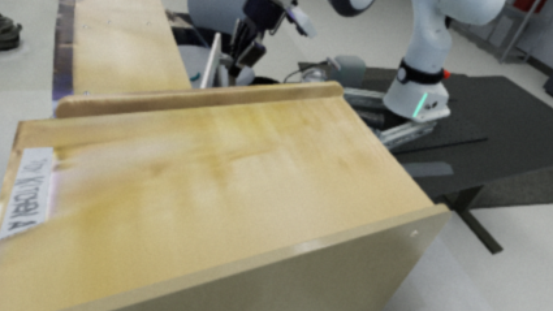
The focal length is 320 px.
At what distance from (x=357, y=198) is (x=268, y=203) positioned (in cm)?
10.2

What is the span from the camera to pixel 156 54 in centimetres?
60.0

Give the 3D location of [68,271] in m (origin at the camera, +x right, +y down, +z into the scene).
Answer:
(-0.163, 0.093, 0.274)

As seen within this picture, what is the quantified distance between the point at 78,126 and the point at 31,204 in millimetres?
119

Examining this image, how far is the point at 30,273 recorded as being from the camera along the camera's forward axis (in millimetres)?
271

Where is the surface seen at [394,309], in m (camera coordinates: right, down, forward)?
(0.503, 0.652, 1.274)

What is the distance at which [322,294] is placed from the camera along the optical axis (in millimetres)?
357

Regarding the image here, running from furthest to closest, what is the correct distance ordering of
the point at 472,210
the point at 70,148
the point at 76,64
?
the point at 472,210, the point at 76,64, the point at 70,148

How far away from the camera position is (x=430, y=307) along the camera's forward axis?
4.219ft

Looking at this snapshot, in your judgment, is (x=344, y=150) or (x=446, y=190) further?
(x=446, y=190)

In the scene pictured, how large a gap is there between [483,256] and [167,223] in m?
1.73

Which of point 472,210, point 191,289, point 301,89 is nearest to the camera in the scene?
point 191,289

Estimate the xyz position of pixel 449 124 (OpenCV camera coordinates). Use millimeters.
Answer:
(606, -109, 1077)

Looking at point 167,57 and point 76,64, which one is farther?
point 167,57

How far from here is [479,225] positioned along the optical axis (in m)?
1.64

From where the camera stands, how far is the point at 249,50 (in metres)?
0.67

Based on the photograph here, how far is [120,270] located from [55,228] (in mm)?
75

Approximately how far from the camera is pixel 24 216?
0.31m

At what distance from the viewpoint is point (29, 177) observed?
1.130 ft

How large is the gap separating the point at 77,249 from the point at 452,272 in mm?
1596

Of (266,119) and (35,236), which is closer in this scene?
(35,236)

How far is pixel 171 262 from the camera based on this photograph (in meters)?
0.29

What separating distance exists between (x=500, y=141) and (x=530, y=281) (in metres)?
0.90
